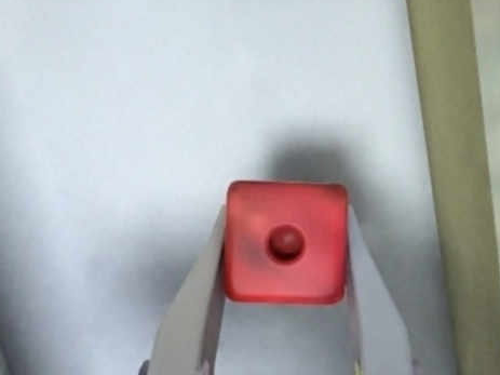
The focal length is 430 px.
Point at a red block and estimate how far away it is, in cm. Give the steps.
Position in the image: (272, 245)
Edges: (224, 240), (346, 244)
Apparent size = sqrt((346 - 224)^2 + (244 - 240)^2) = 122 px
True size: about 3.5 cm
Distance = focal length * true size / apparent size = 430 * 3.5 / 122 = 12.3 cm
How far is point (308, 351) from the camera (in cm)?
20.7
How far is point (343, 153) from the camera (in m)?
0.188
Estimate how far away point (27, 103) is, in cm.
18.1
